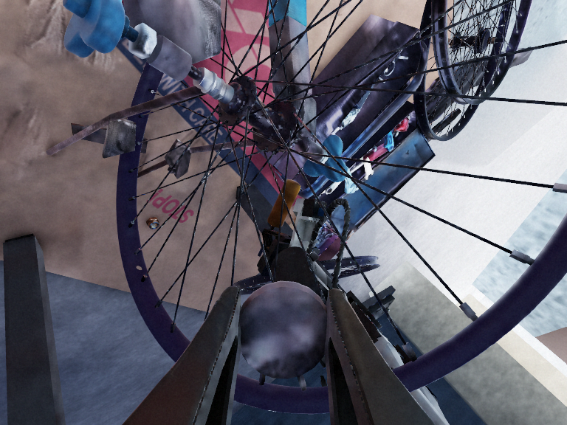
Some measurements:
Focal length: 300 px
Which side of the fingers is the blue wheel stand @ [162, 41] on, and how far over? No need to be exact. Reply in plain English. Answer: Laterally, the blue wheel stand @ [162, 41] lies away from the gripper tips by 9cm to the left.
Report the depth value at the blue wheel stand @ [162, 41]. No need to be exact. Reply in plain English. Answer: The depth of the blue wheel stand @ [162, 41] is 20cm.
